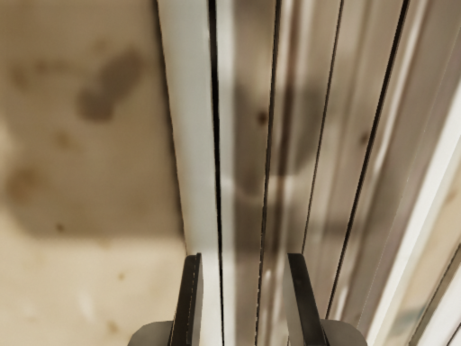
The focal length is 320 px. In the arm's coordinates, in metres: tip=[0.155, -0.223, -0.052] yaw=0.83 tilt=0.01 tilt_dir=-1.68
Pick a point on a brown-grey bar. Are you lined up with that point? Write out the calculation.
Brown-grey bar: pixel (346, 132)
Going straight down, the gripper lands at: (240, 201)
Gap right in the picture ≈ 0.046 m
Gap up in the picture ≈ 0.038 m
Picture right, in the arm's axes = (cos(yaw), sin(yaw)) = (cos(0.83), sin(0.83)) = (0.675, 0.738)
Picture up, in the arm's axes = (-sin(yaw), cos(yaw)) = (-0.738, 0.675)
Move = gap right * picture right + gap up * picture up = 0.046 * (0.675, 0.738) + 0.038 * (-0.738, 0.675) = (0.003, 0.060) m
Goal = tip + move = (0.155, -0.223) + (0.003, 0.060) = (0.158, -0.163) m
Distance to move = sqrt(0.003^2 + 0.060^2) = 0.060 m
Lined up (within 0.02 m)? 0.060 >= 0.02, so no
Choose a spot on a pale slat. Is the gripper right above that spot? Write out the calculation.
Pale slat: pixel (415, 200)
Going straight down, the gripper lands at: (240, 201)
Gap right in the picture ≈ 0.091 m
Gap up in the picture ≈ -0.001 m
Picture right, in the arm's axes = (cos(yaw), sin(yaw)) = (cos(0.83), sin(0.83)) = (0.675, 0.738)
Picture up, in the arm's axes = (-sin(yaw), cos(yaw)) = (-0.738, 0.675)
Move = gap right * picture right + gap up * picture up = 0.091 * (0.675, 0.738) + (-0.001) * (-0.738, 0.675) = (0.062, 0.066) m
Goal = tip + move = (0.155, -0.223) + (0.062, 0.066) = (0.217, -0.157) m
Distance to move = sqrt(0.062^2 + 0.066^2) = 0.091 m
Lined up (within 0.02 m)? 0.091 >= 0.02, so no
